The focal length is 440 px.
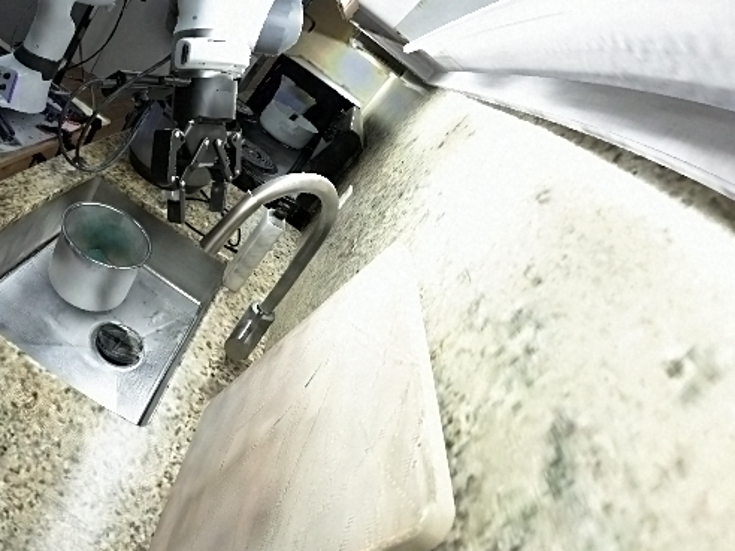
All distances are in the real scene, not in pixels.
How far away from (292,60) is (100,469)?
192.6 centimetres

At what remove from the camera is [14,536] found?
28.7cm

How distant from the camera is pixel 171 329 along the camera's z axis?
894 millimetres

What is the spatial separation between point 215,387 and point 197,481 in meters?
0.250

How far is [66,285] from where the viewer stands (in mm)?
706

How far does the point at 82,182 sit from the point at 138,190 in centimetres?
13.3

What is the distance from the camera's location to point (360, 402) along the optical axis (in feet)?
1.006

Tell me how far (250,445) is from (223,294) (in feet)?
1.674

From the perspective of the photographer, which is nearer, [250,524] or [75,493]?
[250,524]

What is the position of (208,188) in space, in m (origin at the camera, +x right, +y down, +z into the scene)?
(-0.434, -0.242, 1.152)

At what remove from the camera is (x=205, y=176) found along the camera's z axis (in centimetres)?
101.4

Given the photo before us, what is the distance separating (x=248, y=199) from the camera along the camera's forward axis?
499mm

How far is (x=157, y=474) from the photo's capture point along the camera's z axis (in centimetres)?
47.3

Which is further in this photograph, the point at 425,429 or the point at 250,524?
the point at 250,524

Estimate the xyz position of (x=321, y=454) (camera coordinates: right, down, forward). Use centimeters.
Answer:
(-3.1, 12.5, 29.2)

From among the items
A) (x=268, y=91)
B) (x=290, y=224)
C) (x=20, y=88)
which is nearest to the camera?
(x=20, y=88)

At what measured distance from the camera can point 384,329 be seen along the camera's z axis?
364 mm
